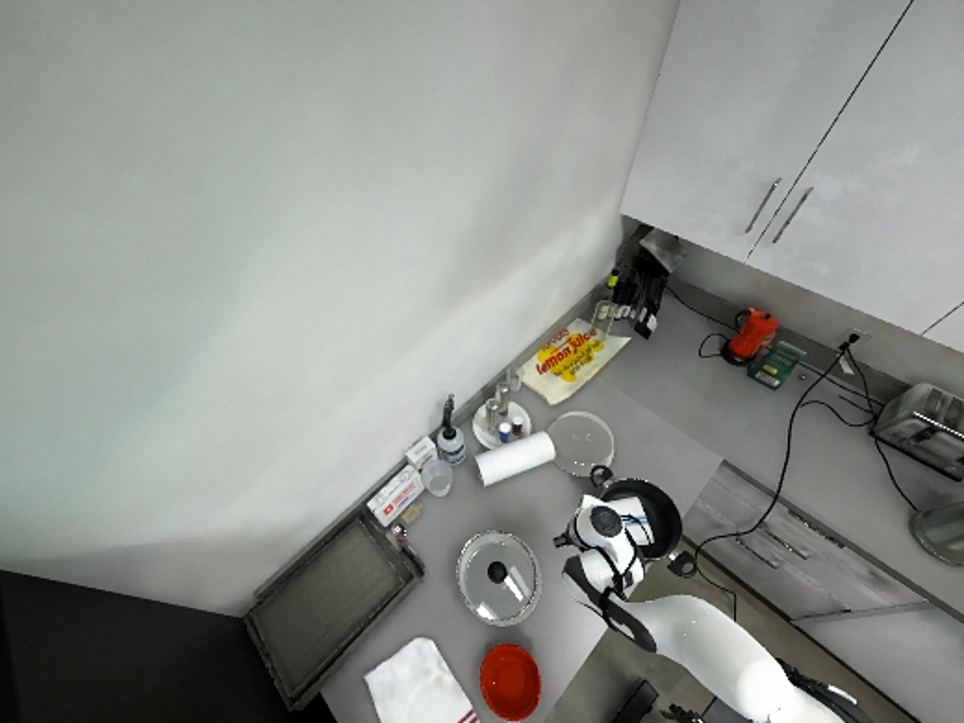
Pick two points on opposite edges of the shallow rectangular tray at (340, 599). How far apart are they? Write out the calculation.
True size ≈ 27.8 cm
Opposite edges: (294, 574), (352, 639)
Apparent size = √((352 − 294)² + (639 − 574)²) = 87 px
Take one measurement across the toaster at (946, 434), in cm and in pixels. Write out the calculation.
True size ≈ 25.2 cm
Opposite edges: (932, 468), (963, 398)
Apparent size = √((963 − 932)² + (468 − 398)²) = 77 px
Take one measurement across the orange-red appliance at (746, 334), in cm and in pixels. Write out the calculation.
True size ≈ 24.5 cm
Opposite edges: (727, 363), (763, 311)
Apparent size = √((763 − 727)² + (363 − 311)²) = 63 px
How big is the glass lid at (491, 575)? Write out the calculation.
True size ≈ 24.8 cm
Opposite edges: (456, 575), (537, 575)
Apparent size = 537 − 456 = 81 px
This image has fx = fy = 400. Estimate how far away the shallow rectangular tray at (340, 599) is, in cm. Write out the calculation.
Distance = focal length × true size ÷ apparent size = 400 × 27.8 ÷ 87 = 127.8 cm
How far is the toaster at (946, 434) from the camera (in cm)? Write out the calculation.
Distance = focal length × true size ÷ apparent size = 400 × 25.2 ÷ 77 = 130.9 cm
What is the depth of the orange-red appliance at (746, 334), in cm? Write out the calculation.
Distance = focal length × true size ÷ apparent size = 400 × 24.5 ÷ 63 = 155.6 cm
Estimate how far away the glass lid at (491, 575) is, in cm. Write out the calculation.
Distance = focal length × true size ÷ apparent size = 400 × 24.8 ÷ 81 = 122.5 cm
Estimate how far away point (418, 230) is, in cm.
88.0
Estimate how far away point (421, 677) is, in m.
1.153
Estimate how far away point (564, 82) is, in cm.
94.8
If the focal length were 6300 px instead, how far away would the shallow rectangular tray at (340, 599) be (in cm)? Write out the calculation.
Distance = focal length × true size ÷ apparent size = 6300 × 27.8 ÷ 87 = 2013.1 cm
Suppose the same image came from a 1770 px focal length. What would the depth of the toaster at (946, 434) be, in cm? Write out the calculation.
Distance = focal length × true size ÷ apparent size = 1770 × 25.2 ÷ 77 = 579.3 cm
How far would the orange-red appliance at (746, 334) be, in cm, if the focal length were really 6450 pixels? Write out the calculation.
Distance = focal length × true size ÷ apparent size = 6450 × 24.5 ÷ 63 = 2508.3 cm
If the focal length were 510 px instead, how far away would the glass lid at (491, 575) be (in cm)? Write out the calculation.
Distance = focal length × true size ÷ apparent size = 510 × 24.8 ÷ 81 = 156.1 cm
